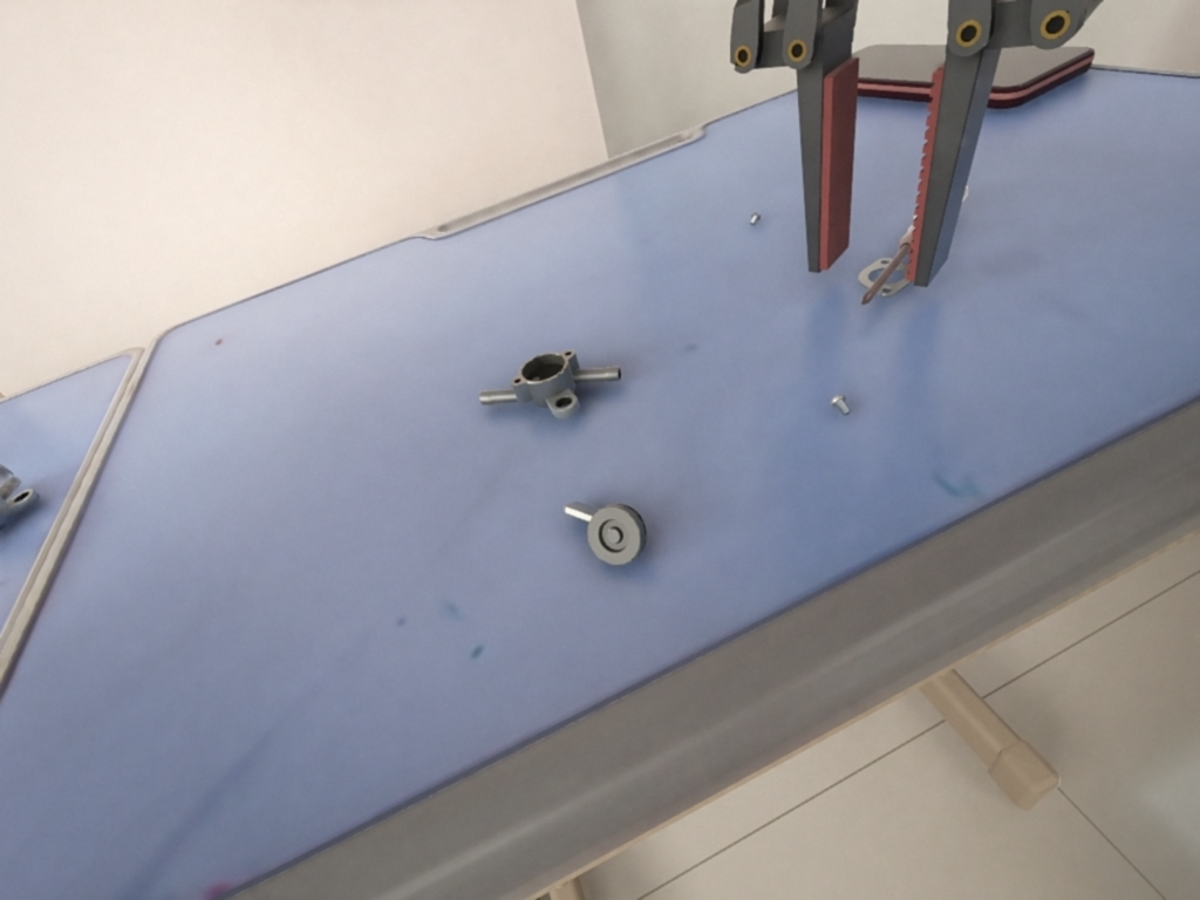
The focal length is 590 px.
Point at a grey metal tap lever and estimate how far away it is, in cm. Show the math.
Pixel: (626, 532)
Endpoints: (588, 540), (632, 508)
Apparent size = √((632 − 588)² + (540 − 508)²) = 54 px
Real size ≈ 1.6 cm
Depth = focal length × real size / apparent size = 590 × 1.6 / 54 = 17.5 cm
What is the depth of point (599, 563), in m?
0.17
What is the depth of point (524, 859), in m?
0.13
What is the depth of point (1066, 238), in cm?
23.4
